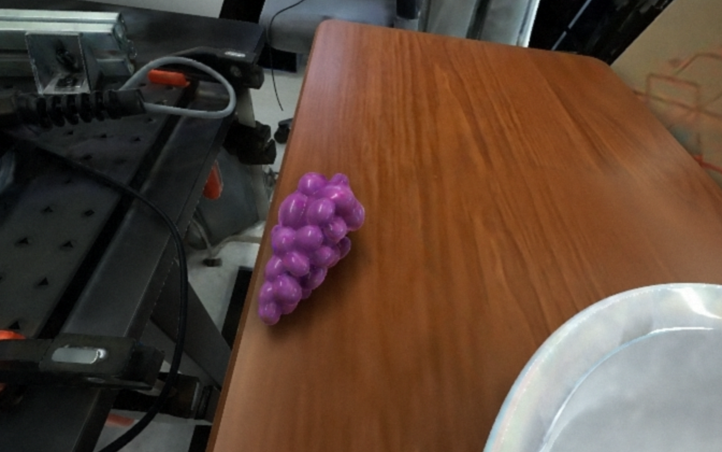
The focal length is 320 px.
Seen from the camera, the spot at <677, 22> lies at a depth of 14 inches.
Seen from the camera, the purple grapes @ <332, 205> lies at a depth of 6 inches.
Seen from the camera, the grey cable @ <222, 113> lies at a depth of 10 inches.
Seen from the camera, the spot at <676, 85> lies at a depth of 13 inches.
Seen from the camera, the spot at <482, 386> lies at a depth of 6 inches.
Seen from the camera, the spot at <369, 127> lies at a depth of 10 inches.
